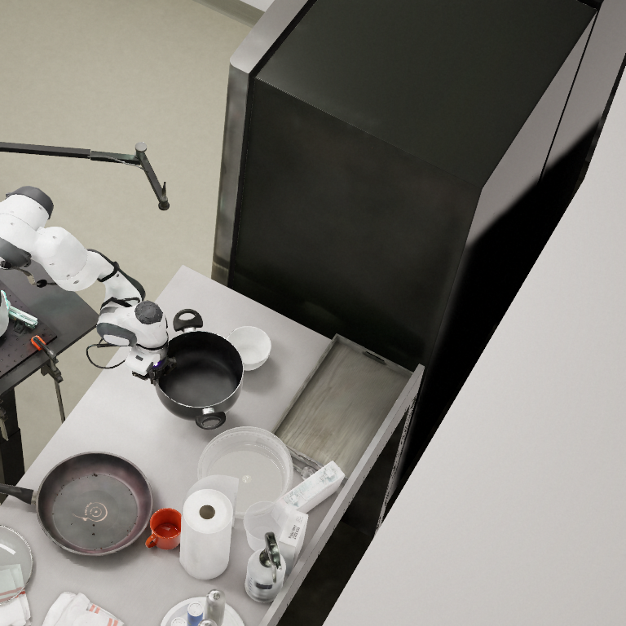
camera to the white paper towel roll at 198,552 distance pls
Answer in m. 4.17 m.
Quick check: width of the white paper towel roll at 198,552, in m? 0.13 m.
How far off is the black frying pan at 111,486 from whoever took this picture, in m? 4.42 m.
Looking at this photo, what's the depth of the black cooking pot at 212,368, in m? 4.52 m.
